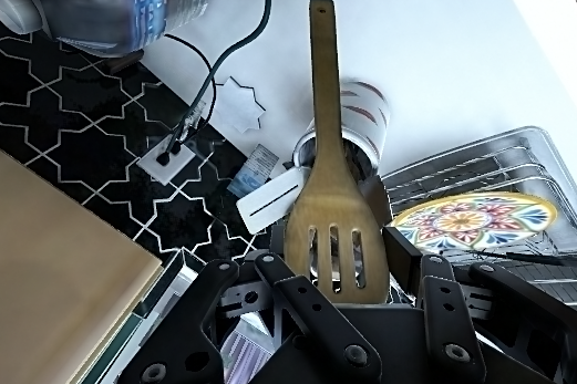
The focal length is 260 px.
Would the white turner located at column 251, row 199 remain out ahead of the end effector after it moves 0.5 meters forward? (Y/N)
N
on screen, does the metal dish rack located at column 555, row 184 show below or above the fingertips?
above
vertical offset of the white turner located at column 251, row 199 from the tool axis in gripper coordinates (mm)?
69 millimeters down
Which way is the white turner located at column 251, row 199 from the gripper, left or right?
left
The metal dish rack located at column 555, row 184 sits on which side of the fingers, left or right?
right
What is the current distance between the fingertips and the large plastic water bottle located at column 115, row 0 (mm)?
379 millimeters
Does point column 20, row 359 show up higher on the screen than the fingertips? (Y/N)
N
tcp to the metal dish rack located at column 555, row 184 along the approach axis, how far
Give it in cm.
19.1 centimeters
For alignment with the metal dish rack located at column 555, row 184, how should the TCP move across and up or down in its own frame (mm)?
342 millimeters to the right; 17 millimeters down
